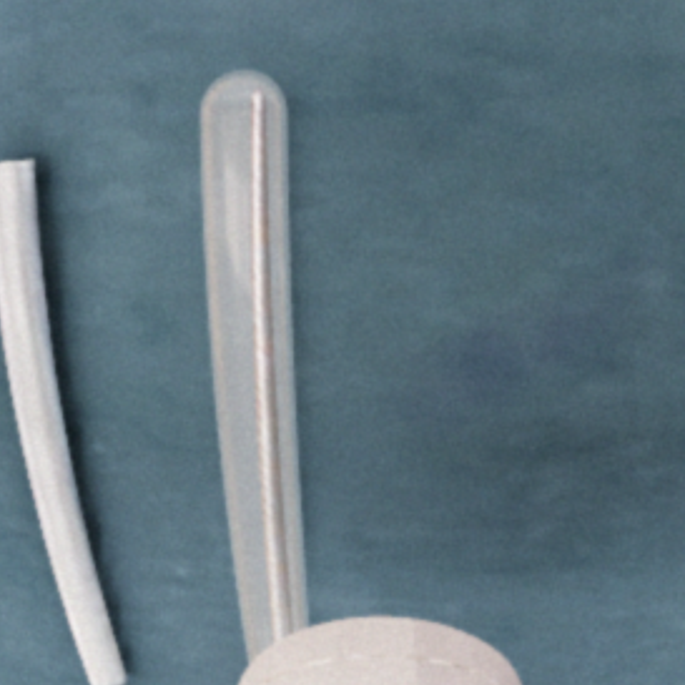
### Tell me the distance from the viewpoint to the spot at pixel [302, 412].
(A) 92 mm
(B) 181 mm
B

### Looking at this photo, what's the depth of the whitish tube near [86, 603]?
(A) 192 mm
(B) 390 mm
A

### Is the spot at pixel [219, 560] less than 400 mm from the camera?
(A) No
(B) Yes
B

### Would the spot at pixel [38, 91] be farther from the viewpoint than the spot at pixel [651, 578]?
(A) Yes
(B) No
B

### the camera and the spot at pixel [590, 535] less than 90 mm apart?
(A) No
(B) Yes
A

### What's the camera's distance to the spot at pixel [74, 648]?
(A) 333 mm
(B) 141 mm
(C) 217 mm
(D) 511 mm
C

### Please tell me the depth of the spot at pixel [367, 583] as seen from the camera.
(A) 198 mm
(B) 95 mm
A

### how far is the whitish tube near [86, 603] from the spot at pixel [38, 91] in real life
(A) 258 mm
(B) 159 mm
B

